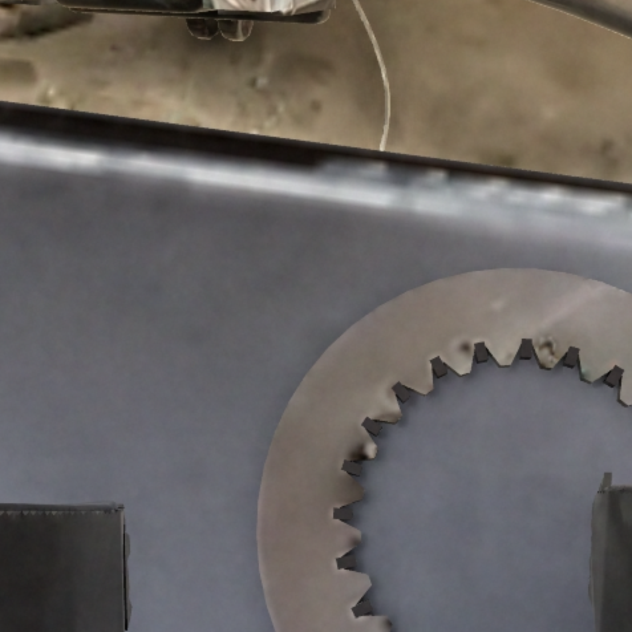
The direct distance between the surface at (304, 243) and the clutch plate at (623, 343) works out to 6.4cm.
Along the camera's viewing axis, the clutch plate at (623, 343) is 15.7cm out.
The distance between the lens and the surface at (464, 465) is 15.5cm.
